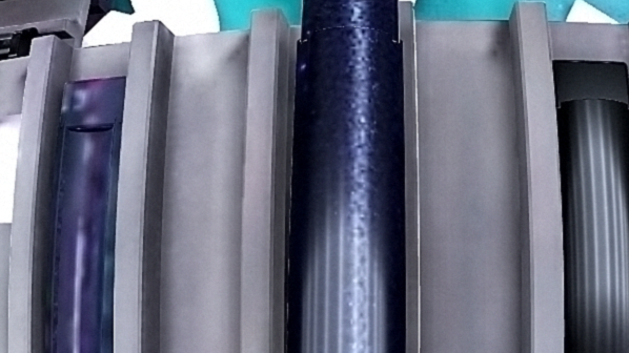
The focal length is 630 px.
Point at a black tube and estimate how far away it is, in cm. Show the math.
Position in the image: (351, 161)
Edges: (287, 313), (405, 314)
Apparent span = √((405 - 287)² + (314 - 313)²) = 118 px
True span ≈ 2.2 cm
Distance = focal length · true span / apparent span = 630 · 2.2 / 118 = 11.7 cm
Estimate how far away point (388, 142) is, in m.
0.121
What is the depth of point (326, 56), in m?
0.122
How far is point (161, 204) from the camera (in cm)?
15.7
